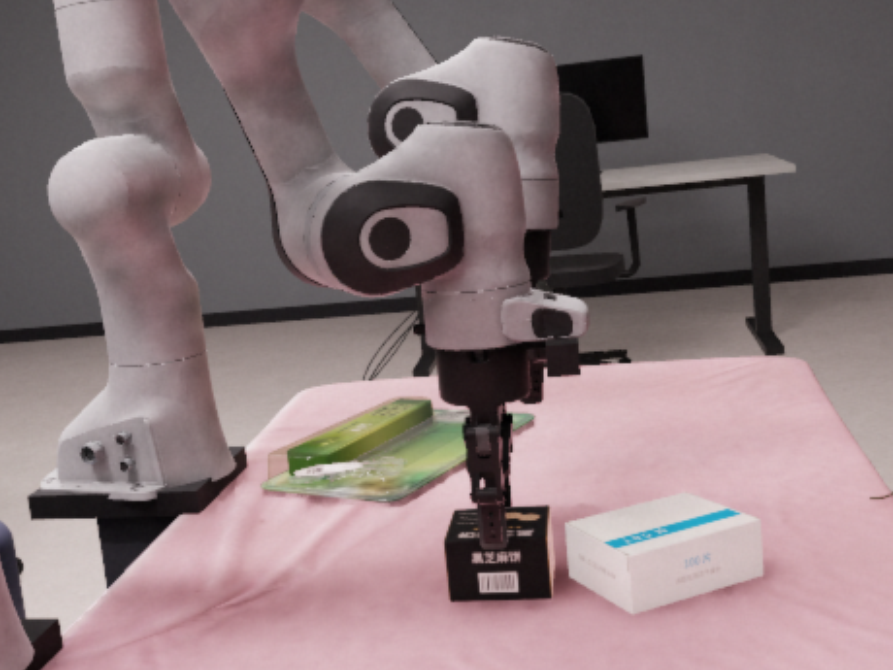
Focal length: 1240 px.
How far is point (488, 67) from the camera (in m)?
1.136
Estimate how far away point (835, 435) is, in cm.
133.9
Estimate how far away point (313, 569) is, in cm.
112.7
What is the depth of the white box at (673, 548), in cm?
98.3
